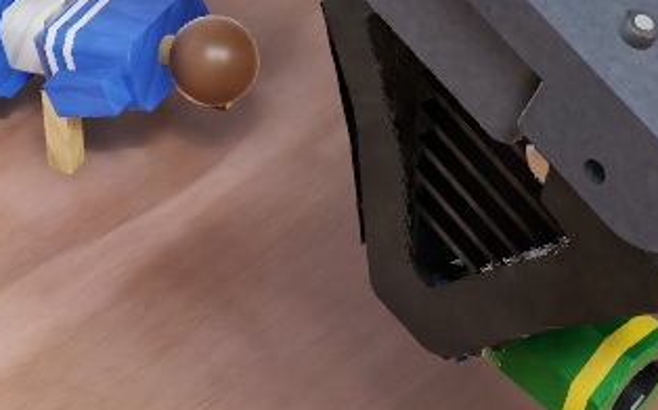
distance the spot at pixel (533, 377) to the spot at pixel (229, 203) (centimetres) ... 11
the spot at pixel (292, 26) distance from lens (centimetres) ... 43
the spot at pixel (105, 268) distance from the spot at pixel (166, 74) (centimetres) ... 4
the spot at pixel (254, 247) camera depth (centimetres) ... 38
distance between the spot at pixel (254, 247) and the spot at pixel (36, 3) (centimetres) ... 6
